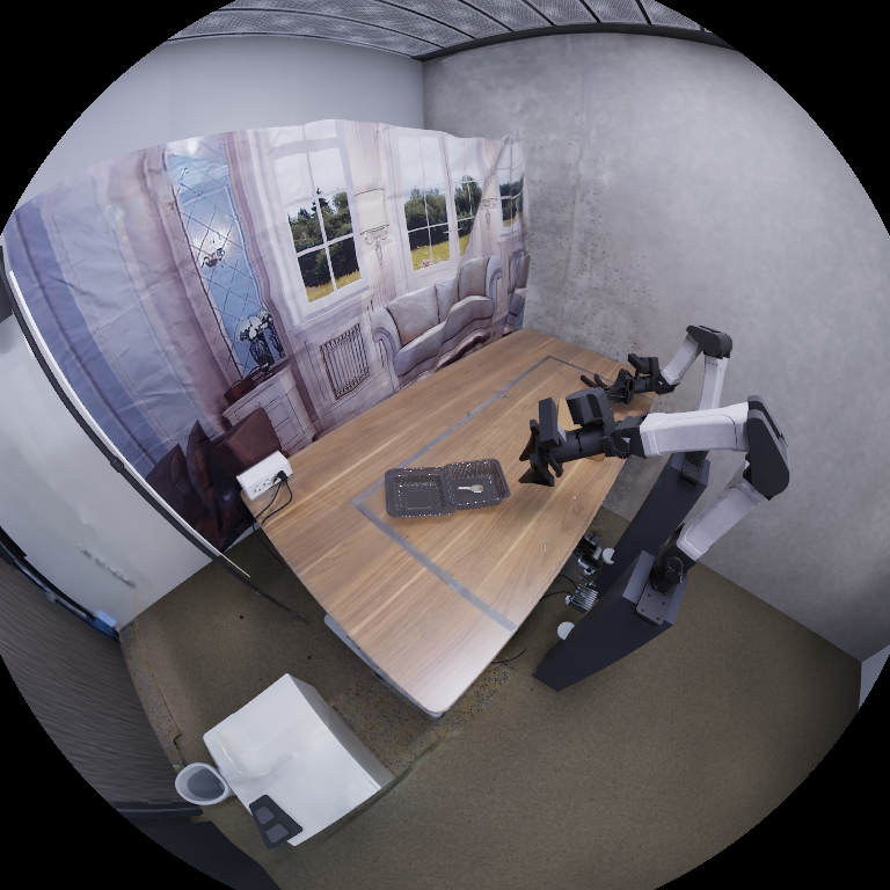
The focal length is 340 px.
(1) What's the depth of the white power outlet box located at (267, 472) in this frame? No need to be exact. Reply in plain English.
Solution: 78 centimetres or so.
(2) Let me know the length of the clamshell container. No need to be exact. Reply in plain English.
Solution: Probably 28 centimetres.
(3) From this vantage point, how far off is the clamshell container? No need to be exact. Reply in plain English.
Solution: 82 centimetres or so.
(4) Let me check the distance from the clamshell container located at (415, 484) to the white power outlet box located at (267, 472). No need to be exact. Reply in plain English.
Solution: Best guess: 38 centimetres.
